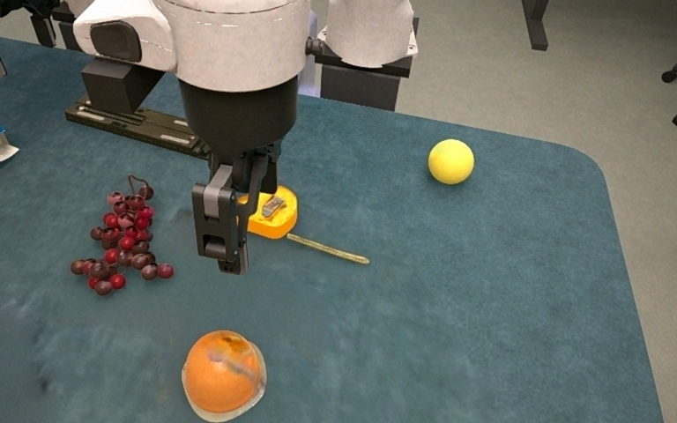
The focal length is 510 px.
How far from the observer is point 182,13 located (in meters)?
0.256

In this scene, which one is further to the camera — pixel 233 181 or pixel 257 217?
pixel 257 217

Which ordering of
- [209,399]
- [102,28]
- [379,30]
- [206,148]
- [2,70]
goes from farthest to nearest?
[379,30]
[206,148]
[2,70]
[209,399]
[102,28]

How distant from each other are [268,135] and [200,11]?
9.0cm

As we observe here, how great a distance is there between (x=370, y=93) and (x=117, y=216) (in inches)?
19.99

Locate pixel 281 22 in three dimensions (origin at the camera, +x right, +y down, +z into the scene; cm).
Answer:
(-3.0, -9.9, 26.6)

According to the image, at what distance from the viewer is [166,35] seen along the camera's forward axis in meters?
0.268

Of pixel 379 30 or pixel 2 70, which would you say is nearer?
pixel 2 70

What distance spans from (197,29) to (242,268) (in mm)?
189

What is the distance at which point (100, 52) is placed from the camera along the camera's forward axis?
0.292 meters

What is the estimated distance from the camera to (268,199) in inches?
24.90

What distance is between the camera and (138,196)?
1.945 feet

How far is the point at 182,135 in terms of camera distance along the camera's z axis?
719 millimetres

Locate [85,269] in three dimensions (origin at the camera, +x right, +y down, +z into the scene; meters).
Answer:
(-0.269, 0.061, 0.542)

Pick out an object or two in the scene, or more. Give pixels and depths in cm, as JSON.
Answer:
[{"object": "orange jelly cup", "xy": [214, 372], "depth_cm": 44.4}, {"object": "yellow ball", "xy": [454, 159], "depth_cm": 66.8}]

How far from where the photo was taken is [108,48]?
28.9 cm

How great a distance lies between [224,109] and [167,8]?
6.3 centimetres

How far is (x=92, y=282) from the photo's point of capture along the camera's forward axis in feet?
1.784
